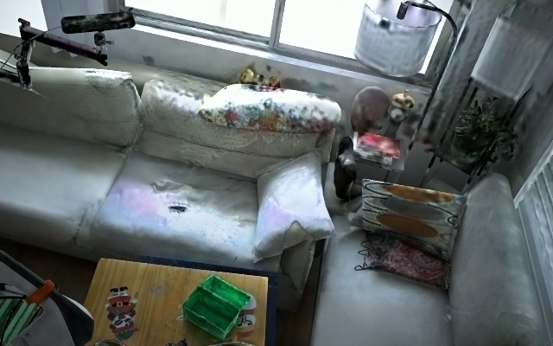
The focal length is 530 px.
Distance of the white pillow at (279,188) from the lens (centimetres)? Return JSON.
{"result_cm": 252}

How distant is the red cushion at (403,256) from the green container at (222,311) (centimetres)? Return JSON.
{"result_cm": 113}

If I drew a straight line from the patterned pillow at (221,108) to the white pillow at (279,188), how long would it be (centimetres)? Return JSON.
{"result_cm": 48}

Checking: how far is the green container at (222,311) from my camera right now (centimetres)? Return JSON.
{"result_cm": 147}

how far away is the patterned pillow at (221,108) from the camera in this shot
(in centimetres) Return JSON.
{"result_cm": 258}

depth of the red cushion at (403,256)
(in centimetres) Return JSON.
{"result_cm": 234}

